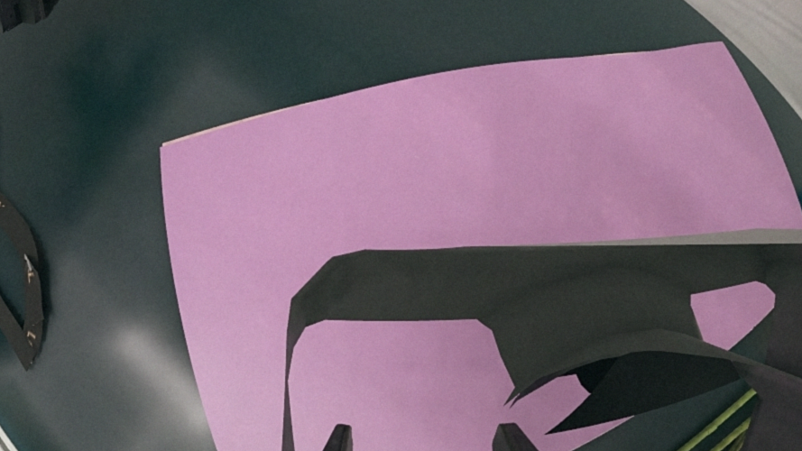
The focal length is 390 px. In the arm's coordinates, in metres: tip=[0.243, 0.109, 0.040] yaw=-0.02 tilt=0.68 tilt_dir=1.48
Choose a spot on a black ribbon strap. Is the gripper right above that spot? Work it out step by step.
Black ribbon strap: pixel (2, 211)
Where the gripper would land: (399, 385)
Error right in the picture ~ -0.313 m
Error up in the picture ~ 0.087 m
Picture right, in the arm's axes = (cos(yaw), sin(yaw)) = (cos(-0.02), sin(-0.02)) = (1.000, -0.020)
Picture up, in the arm's axes = (-sin(yaw), cos(yaw)) = (0.020, 1.000)
Move = error right * picture right + error up * picture up = -0.313 * (1.000, -0.020) + 0.087 * (0.020, 1.000) = (-0.311, 0.093) m
New position = tip + move = (0.243, 0.109) + (-0.311, 0.093) = (-0.068, 0.202) m
Length of the move = sqrt((-0.311)**2 + 0.093**2) = 0.325 m
Lined up (within 0.02 m)? 0.325 >= 0.02, so no
